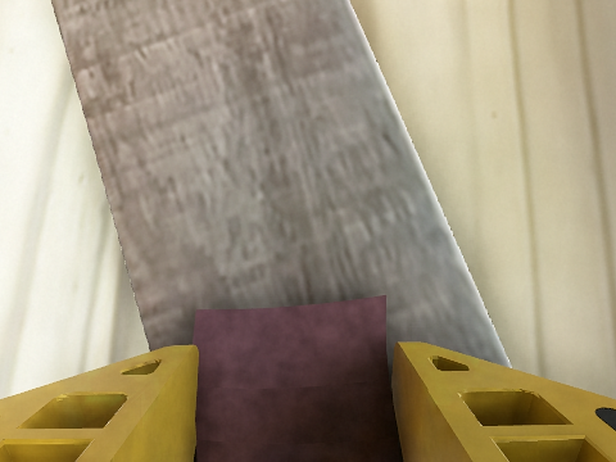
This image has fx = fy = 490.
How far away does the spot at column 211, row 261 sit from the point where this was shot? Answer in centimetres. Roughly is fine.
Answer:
11 centimeters
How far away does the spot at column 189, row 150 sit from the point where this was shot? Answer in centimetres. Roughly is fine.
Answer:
11 centimeters
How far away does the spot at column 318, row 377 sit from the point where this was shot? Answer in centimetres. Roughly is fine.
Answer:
9 centimeters
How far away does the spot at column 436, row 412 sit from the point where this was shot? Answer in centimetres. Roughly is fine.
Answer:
7 centimeters
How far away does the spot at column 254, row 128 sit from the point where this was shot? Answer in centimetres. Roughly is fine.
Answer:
11 centimeters
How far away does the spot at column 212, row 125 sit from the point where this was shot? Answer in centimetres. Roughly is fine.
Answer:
11 centimeters
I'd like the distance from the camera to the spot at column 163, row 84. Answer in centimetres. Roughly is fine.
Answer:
12 centimeters
